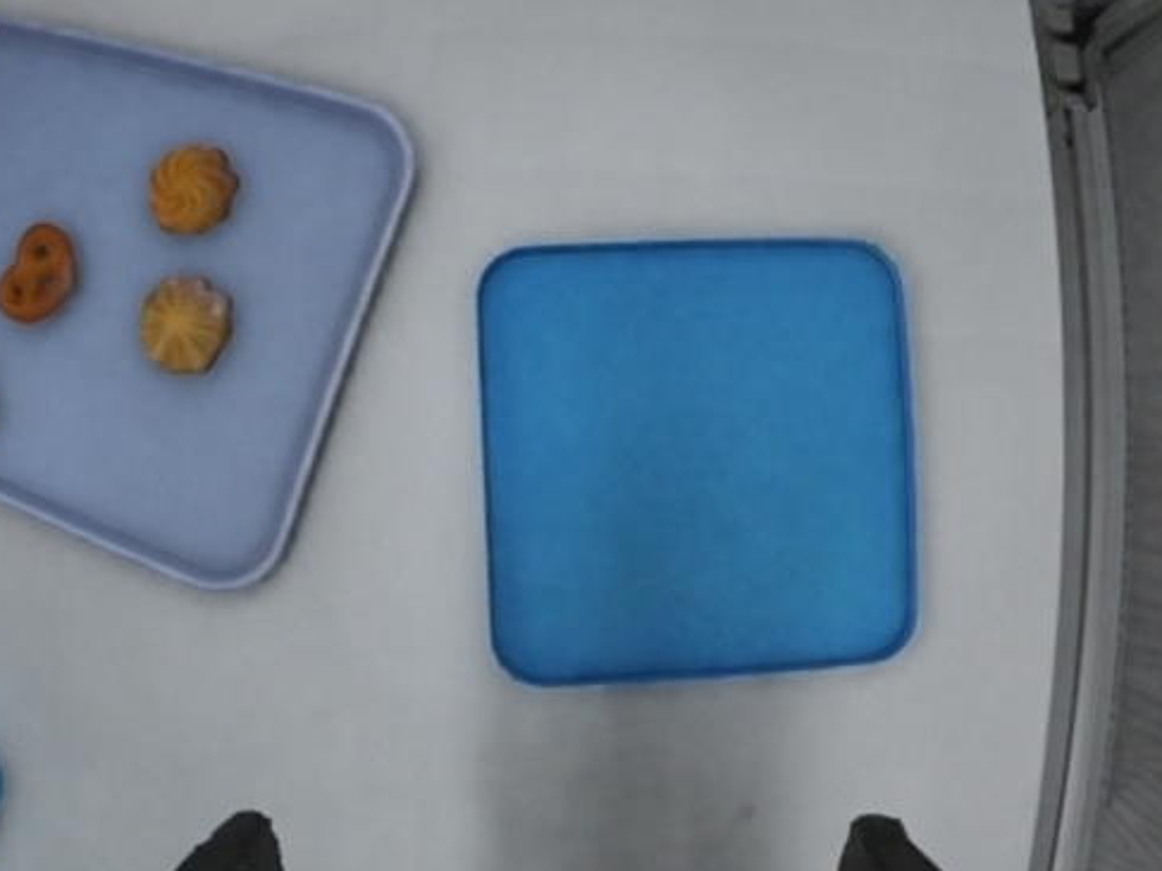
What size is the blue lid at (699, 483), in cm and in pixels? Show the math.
Physical size ≈ 19.0 cm
Endpoints: (689, 239), (708, 680)
Size in pixels = sqrt((708 - 689)^2 + (680 - 239)^2) = 441 px
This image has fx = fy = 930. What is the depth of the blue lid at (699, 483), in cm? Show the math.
Distance = focal length * physical size / size in pixels = 930 * 19.0 / 441 = 40.1 cm
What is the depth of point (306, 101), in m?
0.389
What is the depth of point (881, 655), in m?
0.383
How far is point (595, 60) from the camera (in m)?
0.395
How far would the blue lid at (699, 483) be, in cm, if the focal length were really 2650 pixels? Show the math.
Distance = focal length * physical size / size in pixels = 2650 * 19.0 / 441 = 114.2 cm
